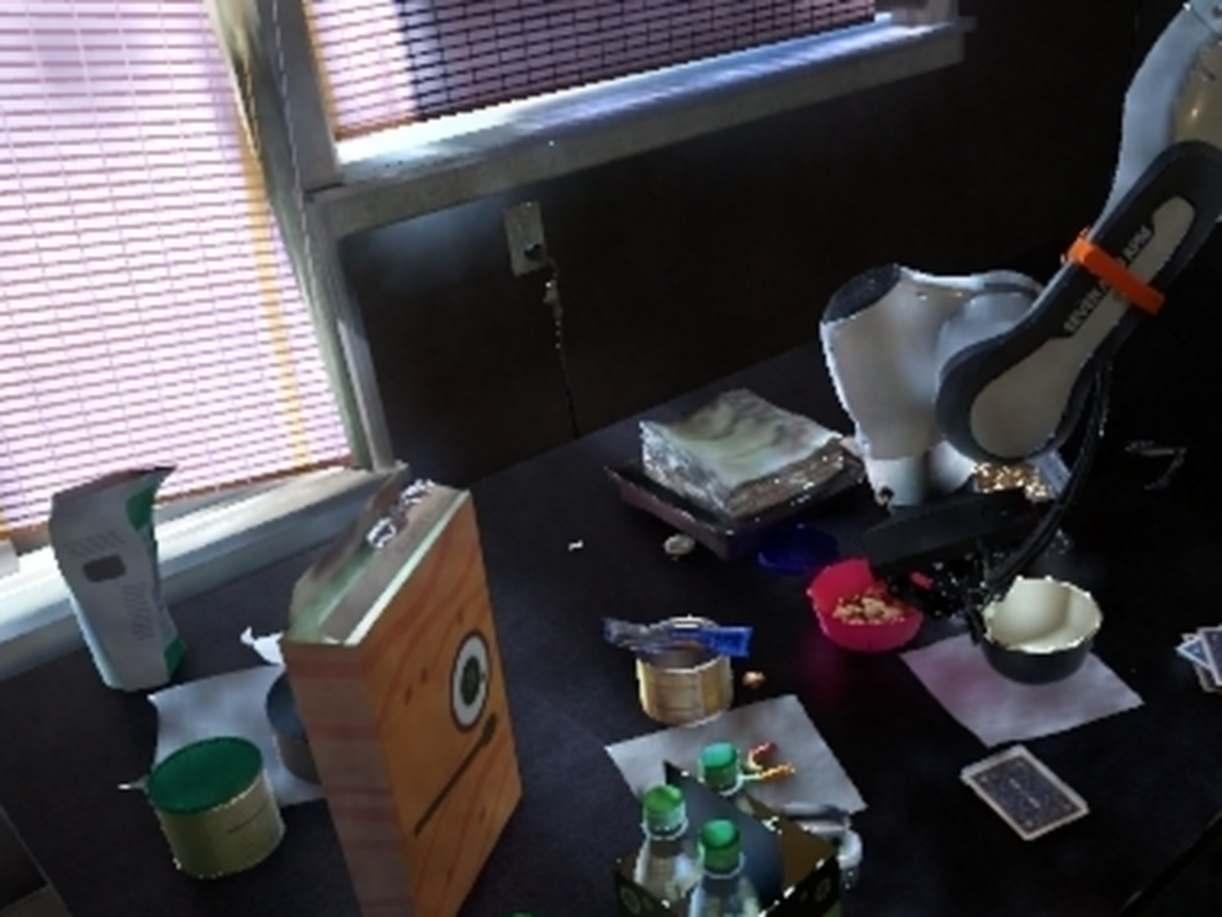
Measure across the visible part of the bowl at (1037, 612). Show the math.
Real span ≈ 11.6 cm
Edge pixels: (990, 666), (1090, 595)
Span in the image = sqrt((1090 - 990)^2 + (666 - 595)^2) = 123 px
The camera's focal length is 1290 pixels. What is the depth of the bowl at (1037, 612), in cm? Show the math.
Distance = focal length * real span / span in the image = 1290 * 11.6 / 123 = 121.7 cm
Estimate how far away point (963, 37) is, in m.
2.709
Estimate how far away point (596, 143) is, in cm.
213.2
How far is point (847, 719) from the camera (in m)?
1.161
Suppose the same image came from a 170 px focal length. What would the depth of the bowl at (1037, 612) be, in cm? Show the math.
Distance = focal length * real span / span in the image = 170 * 11.6 / 123 = 16.0 cm
